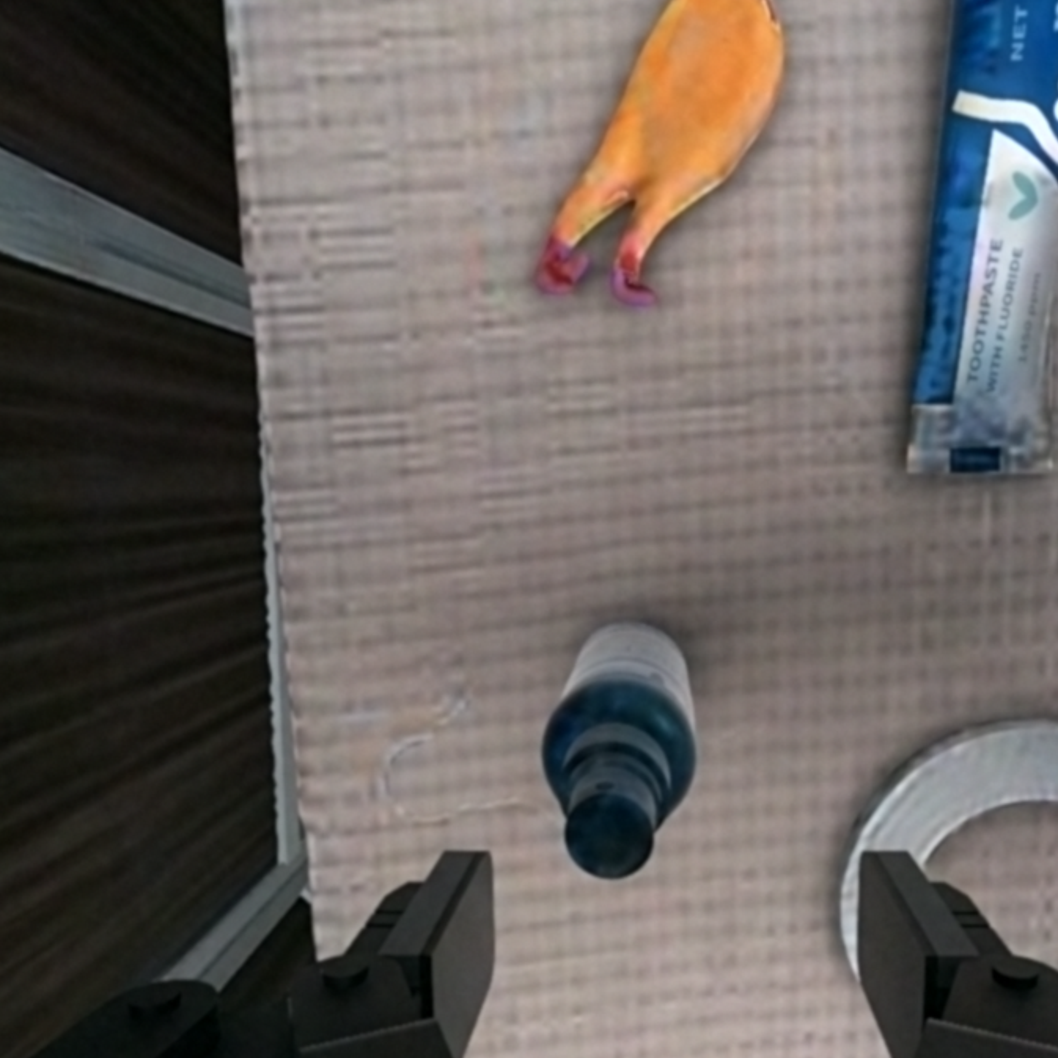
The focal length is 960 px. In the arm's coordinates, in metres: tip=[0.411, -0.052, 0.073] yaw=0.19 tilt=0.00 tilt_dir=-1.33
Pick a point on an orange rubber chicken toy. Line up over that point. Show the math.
Orange rubber chicken toy: at (701, 35)
Where the gripper would land: (672, 769)
Gap right in the image ≈ 0.008 m
Gap up in the image ≈ 0.193 m
Image right, in the arm's axes = (cos(yaw), sin(yaw)) = (cos(0.19), sin(0.19)) = (0.982, 0.189)
Image up, in the arm's axes = (-sin(yaw), cos(yaw)) = (-0.189, 0.982)
Move = gap right · image right + gap up · image up = 0.008 · (0.982, 0.189) + 0.193 · (-0.189, 0.982) = (-0.029, 0.191) m
New position = tip + move = (0.411, -0.052) + (-0.029, 0.191) = (0.382, 0.139) m
Distance to move = √((-0.029)² + 0.191²) = 0.193 m
Lined up before moving (within 0.02 m)? 0.193 ≥ 0.02, so no
